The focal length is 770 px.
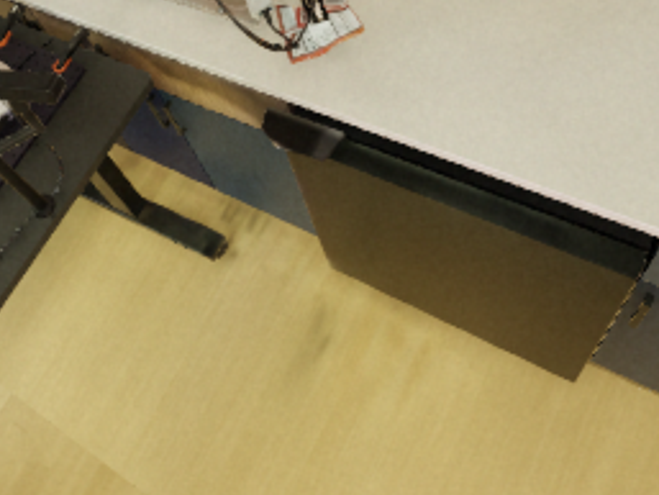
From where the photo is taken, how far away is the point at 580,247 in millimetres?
1322

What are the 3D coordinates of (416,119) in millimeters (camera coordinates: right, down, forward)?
(140, -221, 1344)

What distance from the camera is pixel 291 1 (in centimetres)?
146.4

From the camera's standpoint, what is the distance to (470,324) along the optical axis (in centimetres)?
194.9

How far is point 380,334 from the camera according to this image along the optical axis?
211.2 cm

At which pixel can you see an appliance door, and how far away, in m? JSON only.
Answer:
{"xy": [375, 234], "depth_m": 1.691}

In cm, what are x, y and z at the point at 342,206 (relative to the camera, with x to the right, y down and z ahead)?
(1.8, -9.0, 163.0)

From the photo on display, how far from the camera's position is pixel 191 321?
2.174 metres

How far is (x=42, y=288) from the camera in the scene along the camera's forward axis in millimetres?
2256

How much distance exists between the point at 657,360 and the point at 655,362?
22 mm

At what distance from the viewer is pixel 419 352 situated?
2.088m

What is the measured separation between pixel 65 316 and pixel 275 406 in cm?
66.2

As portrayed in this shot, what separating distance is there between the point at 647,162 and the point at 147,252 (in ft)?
4.618

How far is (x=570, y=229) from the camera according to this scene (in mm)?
1333
